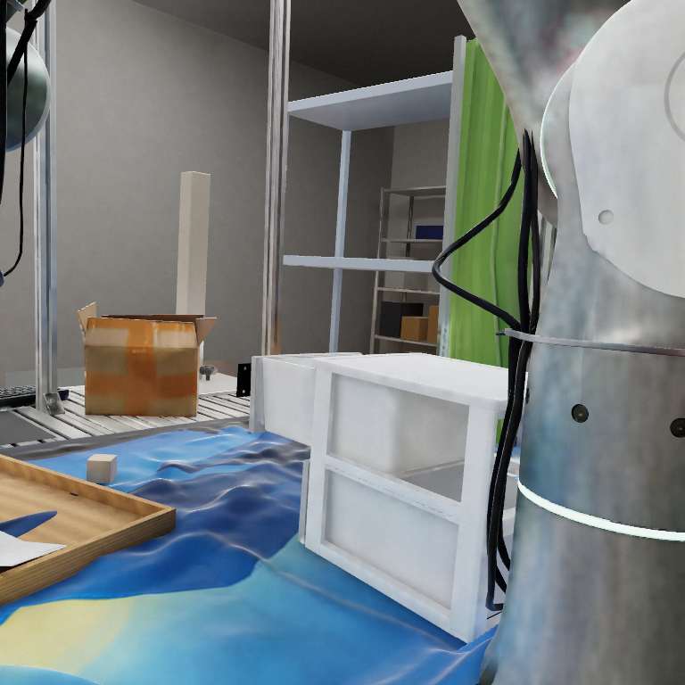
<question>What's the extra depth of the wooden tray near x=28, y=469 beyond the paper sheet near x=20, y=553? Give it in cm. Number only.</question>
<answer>22.7</answer>
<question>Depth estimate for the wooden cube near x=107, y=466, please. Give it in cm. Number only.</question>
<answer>83.2</answer>
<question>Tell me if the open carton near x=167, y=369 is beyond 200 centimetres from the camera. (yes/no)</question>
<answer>no</answer>
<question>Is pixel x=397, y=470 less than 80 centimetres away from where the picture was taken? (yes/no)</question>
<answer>yes</answer>
